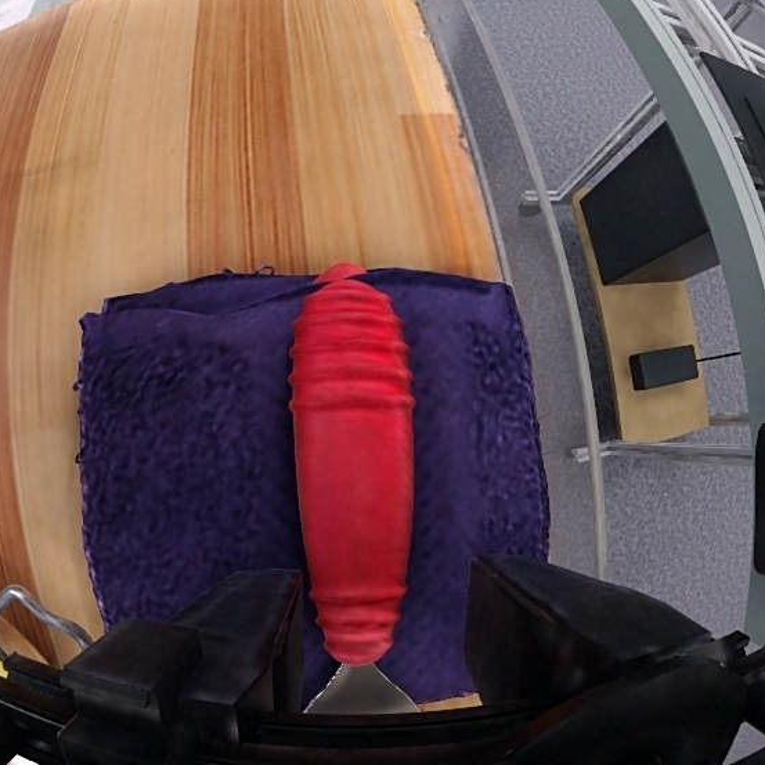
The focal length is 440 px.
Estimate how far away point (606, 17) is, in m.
0.857
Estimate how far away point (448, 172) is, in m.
0.112
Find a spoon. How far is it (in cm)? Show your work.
Position in the image: (354, 495)
Opposite edges: (297, 490), (413, 485)
Size in the image = √((413 − 297)² + (490 − 485)²) = 116 px
Physical size ≈ 2.1 cm
Depth = focal length × physical size ÷ size in the image = 440 × 2.1 ÷ 116 = 8.0 cm
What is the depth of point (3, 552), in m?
0.095
